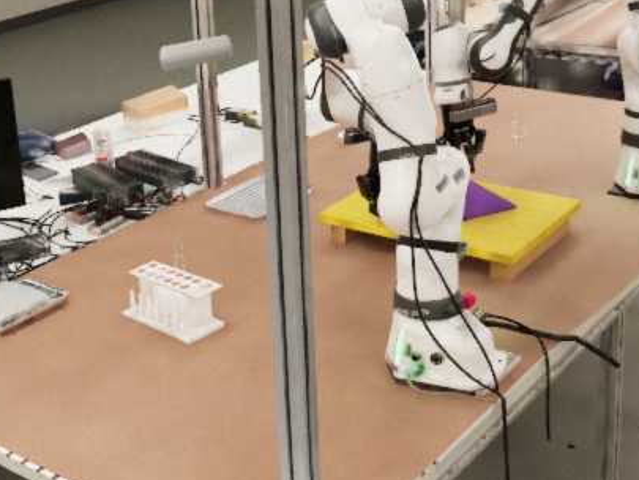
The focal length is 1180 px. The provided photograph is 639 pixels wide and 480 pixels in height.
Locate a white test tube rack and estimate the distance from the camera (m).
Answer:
(193,324), 2.394 m

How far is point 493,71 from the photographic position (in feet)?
8.863

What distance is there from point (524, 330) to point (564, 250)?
45.3cm

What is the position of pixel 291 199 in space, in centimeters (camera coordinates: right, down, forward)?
(-3.5, -4.9, 143.5)

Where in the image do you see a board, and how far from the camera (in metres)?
(496,236), 2.589 metres

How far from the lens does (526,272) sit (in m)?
2.591

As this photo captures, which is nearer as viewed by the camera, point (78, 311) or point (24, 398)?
point (24, 398)

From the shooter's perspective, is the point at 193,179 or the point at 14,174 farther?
the point at 193,179

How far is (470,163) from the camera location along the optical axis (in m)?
2.884

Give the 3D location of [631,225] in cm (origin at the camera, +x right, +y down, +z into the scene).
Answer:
(73.1, -3.7, 280.4)

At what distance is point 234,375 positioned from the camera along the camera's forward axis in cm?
223.3

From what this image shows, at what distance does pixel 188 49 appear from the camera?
143.2cm

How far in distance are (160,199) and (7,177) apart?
0.453 m

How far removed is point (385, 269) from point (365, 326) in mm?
272

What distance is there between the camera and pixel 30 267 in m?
2.707

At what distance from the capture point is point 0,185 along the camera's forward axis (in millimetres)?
2746

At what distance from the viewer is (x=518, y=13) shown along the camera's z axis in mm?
2678

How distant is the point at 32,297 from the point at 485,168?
1314 millimetres

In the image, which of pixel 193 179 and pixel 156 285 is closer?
pixel 156 285
